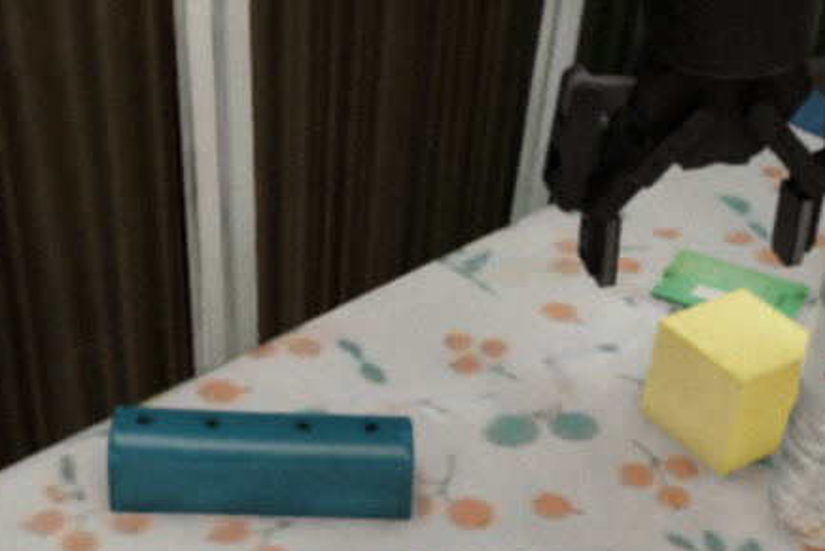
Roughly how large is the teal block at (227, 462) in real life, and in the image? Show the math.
True span: about 16.5 cm
Opposite edges: (108, 459), (414, 467)
Apparent span = sqrt((414 - 108)^2 + (467 - 459)^2) = 306 px
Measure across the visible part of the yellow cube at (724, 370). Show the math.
True span: about 11.3 cm
Opposite edges: (705, 463), (743, 288)
Apparent span = sqrt((743 - 705)^2 + (463 - 288)^2) = 179 px
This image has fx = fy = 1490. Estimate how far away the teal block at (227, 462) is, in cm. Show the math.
Depth = focal length * true span / apparent span = 1490 * 16.5 / 306 = 80.3 cm
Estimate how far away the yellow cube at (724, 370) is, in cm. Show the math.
Depth = focal length * true span / apparent span = 1490 * 11.3 / 179 = 94.1 cm
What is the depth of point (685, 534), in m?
0.833
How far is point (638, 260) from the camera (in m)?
1.064
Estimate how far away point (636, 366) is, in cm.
96.1
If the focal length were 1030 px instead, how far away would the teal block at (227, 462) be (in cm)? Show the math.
Depth = focal length * true span / apparent span = 1030 * 16.5 / 306 = 55.5 cm
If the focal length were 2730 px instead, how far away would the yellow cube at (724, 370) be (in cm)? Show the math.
Depth = focal length * true span / apparent span = 2730 * 11.3 / 179 = 172.3 cm
